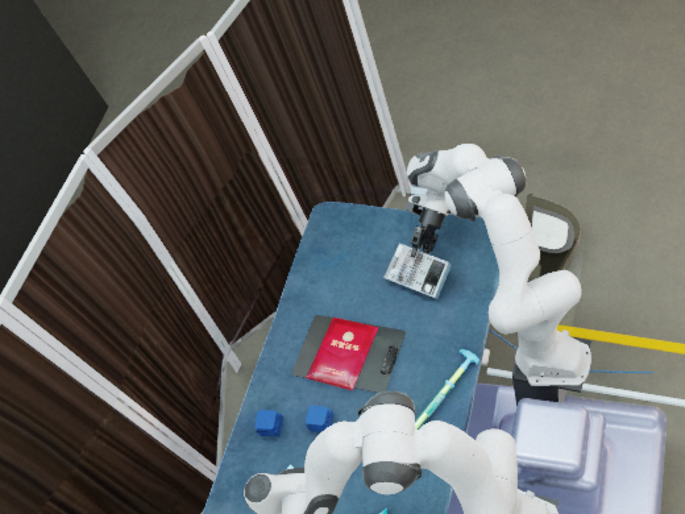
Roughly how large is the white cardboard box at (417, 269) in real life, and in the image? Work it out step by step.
Actual span: about 19.4 cm
Edges: (391, 259), (445, 281)
Span in the image = sqrt((445 - 391)^2 + (281 - 259)^2) = 58 px
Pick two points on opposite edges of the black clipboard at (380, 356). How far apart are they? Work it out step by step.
Actual span: about 21.7 cm
Edges: (369, 391), (390, 328)
Span in the image = sqrt((390 - 369)^2 + (391 - 328)^2) = 66 px
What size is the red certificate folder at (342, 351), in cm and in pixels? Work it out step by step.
Actual span: about 22.3 cm
Edges: (329, 384), (355, 321)
Span in the image = sqrt((355 - 329)^2 + (384 - 321)^2) = 68 px
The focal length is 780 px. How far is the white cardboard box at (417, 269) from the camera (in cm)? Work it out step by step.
Distance = focal length * actual span / span in the image = 780 * 19.4 / 58 = 260.9 cm
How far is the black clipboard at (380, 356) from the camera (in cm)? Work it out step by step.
Distance = focal length * actual span / span in the image = 780 * 21.7 / 66 = 256.5 cm
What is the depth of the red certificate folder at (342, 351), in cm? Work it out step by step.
Distance = focal length * actual span / span in the image = 780 * 22.3 / 68 = 255.8 cm
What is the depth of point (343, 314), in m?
2.517
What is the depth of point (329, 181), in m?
3.002
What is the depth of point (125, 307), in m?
2.258
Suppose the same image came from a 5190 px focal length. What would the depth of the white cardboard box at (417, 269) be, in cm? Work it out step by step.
Distance = focal length * actual span / span in the image = 5190 * 19.4 / 58 = 1736.0 cm
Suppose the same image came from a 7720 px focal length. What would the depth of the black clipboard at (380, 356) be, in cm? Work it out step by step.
Distance = focal length * actual span / span in the image = 7720 * 21.7 / 66 = 2538.2 cm
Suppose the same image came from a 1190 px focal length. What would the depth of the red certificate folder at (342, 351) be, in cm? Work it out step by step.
Distance = focal length * actual span / span in the image = 1190 * 22.3 / 68 = 390.2 cm
